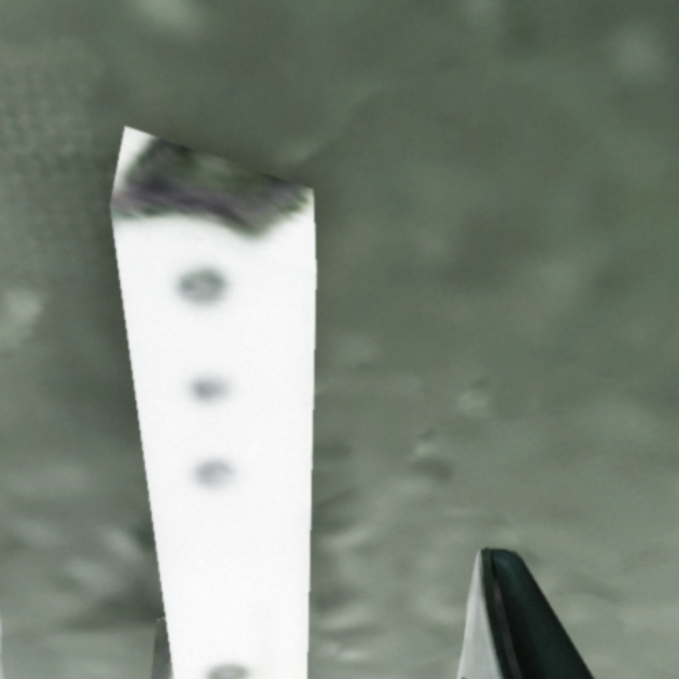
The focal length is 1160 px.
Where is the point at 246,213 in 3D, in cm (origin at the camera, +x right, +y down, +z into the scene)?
(-0.8, -1.1, 10.3)

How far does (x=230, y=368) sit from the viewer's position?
109 mm

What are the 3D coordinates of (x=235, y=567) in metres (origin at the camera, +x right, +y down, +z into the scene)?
(-0.012, 0.025, 0.129)

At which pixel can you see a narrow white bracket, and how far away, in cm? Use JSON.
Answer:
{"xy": [209, 461], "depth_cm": 11.7}

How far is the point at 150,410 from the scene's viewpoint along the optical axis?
11.2 centimetres

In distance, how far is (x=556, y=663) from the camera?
10.3cm

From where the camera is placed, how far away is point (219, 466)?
11.8cm

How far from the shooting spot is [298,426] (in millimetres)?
114

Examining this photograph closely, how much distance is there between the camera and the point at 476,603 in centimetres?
11.4

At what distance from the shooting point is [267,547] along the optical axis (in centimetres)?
12.7

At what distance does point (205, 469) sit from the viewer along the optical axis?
0.387 ft

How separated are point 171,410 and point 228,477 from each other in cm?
1.1
